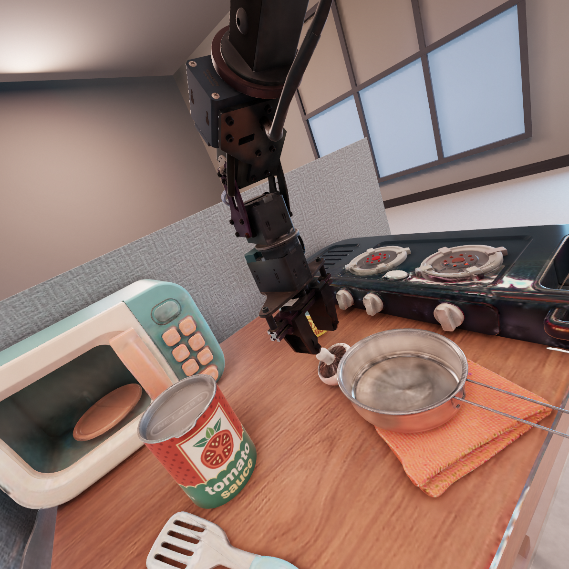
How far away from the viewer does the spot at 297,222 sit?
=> 553 millimeters
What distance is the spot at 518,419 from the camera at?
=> 164 millimeters
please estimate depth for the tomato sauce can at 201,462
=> 204 millimeters
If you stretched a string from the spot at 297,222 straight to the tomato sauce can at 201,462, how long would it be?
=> 436 millimeters
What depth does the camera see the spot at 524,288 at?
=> 245 millimeters
